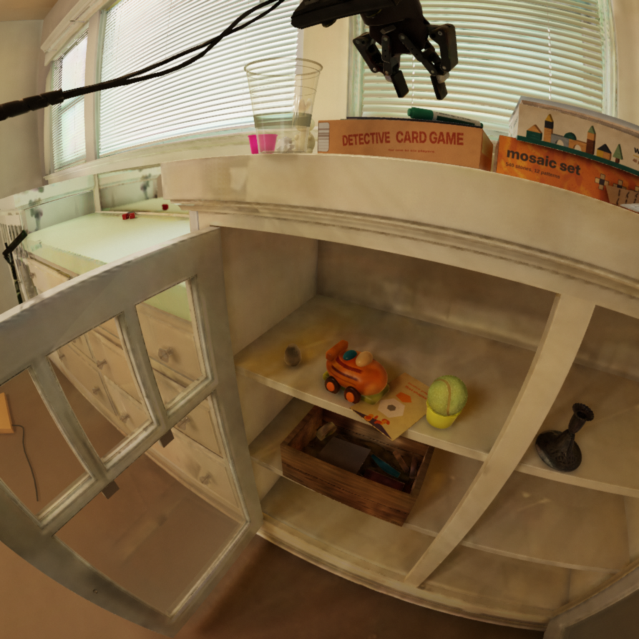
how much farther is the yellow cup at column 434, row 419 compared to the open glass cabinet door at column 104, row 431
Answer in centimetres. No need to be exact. It's 13cm farther away.
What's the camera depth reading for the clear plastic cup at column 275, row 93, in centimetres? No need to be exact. The camera is 28cm from the clear plastic cup at column 275, row 93.
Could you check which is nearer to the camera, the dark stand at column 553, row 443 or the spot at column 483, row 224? The spot at column 483, row 224.
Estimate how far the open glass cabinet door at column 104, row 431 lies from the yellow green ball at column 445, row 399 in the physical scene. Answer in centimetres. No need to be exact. Around 48cm, point to point.
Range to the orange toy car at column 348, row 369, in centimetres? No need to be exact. That's 54cm.
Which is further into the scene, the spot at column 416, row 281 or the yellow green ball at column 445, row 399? The spot at column 416, row 281 is the farther one.
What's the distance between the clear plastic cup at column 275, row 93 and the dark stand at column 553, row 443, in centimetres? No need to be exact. approx 62cm
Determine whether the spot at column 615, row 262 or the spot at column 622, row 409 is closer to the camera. Pretty sure it's the spot at column 615, row 262.
